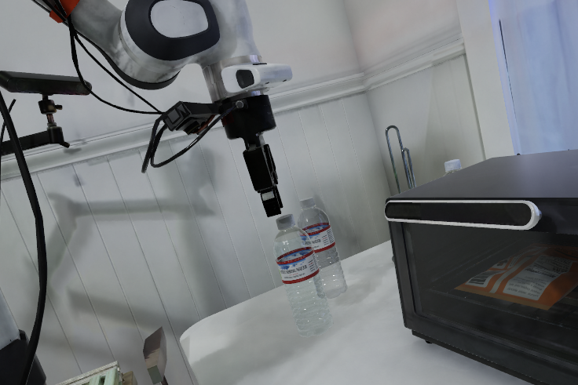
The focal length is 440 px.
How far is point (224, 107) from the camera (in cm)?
62.4
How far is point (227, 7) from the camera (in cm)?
58.8
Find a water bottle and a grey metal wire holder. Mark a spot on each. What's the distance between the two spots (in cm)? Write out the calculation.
Water bottle: at (305, 287), depth ≈ 68.3 cm
Grey metal wire holder: at (403, 154), depth ≈ 83.0 cm
Offset in the image plane ≈ 28.8 cm
Depth offset = 83.0 - 68.3 = 14.7 cm
Distance = √(offset in the image plane² + depth offset²) = √(28.8² + 14.7²) = 32.3 cm
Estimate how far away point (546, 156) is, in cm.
55.7
